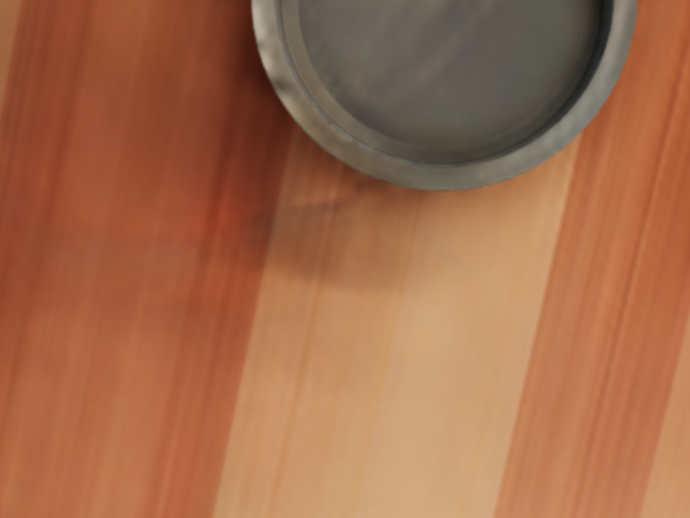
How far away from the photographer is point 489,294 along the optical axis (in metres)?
0.21

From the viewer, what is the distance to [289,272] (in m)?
0.21

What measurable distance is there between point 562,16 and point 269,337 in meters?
0.09

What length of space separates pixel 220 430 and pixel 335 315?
0.114ft

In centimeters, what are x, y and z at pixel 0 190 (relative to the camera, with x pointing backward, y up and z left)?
(-21.1, 1.4, 7.2)

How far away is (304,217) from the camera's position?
0.690 feet

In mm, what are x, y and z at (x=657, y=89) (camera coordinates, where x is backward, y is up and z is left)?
(-207, 35, -64)

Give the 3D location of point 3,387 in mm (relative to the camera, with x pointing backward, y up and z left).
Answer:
(-215, -27, 72)

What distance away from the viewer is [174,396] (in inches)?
8.43

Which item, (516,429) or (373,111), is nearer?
(373,111)

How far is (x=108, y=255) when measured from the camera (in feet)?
0.69

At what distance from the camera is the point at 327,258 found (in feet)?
0.69

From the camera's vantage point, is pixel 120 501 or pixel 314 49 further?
pixel 120 501

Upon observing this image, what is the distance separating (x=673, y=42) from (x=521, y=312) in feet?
0.21

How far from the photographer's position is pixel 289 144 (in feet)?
0.69

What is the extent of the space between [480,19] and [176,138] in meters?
0.07

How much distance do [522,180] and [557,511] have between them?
0.07 m

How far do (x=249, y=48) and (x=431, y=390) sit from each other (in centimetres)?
8.0

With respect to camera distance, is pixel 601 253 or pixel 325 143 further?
pixel 601 253

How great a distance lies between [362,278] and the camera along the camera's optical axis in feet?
0.69

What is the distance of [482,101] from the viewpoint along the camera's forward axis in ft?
0.60
